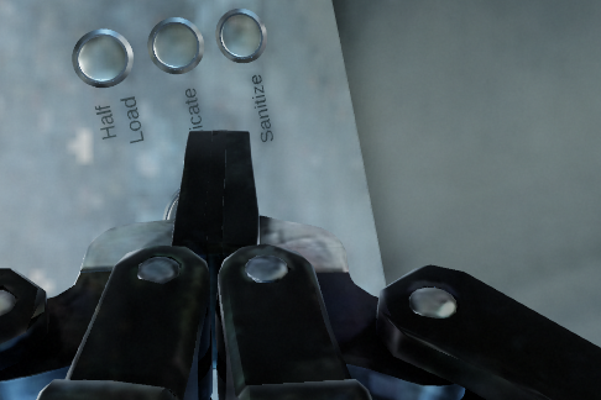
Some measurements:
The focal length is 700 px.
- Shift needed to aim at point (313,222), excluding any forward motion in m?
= right 0.022, down 0.028
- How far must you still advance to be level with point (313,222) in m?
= 0.029
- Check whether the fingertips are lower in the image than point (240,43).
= yes
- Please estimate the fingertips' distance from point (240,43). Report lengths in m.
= 0.044
